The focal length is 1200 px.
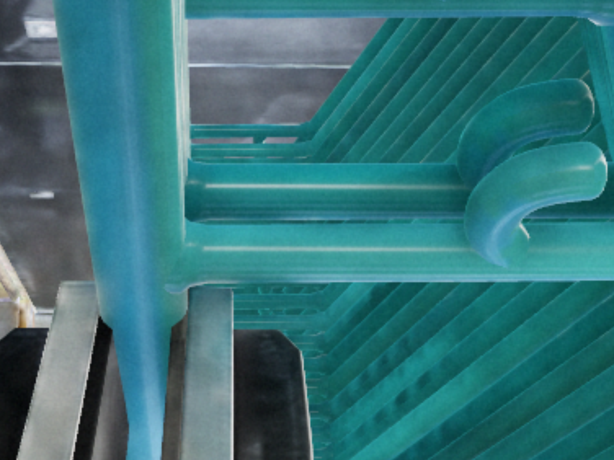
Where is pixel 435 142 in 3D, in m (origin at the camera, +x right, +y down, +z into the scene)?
(0.042, -0.028, 0.396)

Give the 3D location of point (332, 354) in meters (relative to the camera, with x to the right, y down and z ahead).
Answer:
(0.009, 0.044, 0.427)

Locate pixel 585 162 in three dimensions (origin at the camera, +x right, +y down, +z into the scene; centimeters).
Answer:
(2.4, -0.6, 10.4)

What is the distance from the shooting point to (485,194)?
0.352 feet

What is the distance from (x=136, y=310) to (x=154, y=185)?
2.0 cm

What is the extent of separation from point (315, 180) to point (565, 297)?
0.21 meters

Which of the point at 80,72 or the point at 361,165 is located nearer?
the point at 80,72

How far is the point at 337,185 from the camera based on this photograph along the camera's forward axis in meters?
0.12

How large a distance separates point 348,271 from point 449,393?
0.25 m

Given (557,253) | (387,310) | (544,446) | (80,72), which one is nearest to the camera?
(80,72)

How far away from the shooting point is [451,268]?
0.374ft

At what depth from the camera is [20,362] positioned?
12.0 centimetres

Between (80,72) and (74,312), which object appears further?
(74,312)

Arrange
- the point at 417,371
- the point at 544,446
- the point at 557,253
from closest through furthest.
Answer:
the point at 557,253 → the point at 544,446 → the point at 417,371

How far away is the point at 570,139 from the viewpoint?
1.069 feet

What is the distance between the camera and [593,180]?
0.10 meters

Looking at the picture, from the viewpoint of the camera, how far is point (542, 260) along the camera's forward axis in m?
0.12

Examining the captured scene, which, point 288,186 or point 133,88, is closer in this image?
point 133,88

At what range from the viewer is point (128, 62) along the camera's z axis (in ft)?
0.28

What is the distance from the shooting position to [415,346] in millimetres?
379

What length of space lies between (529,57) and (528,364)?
9.1 centimetres

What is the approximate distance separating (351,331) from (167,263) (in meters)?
0.31

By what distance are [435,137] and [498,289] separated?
7.3 centimetres
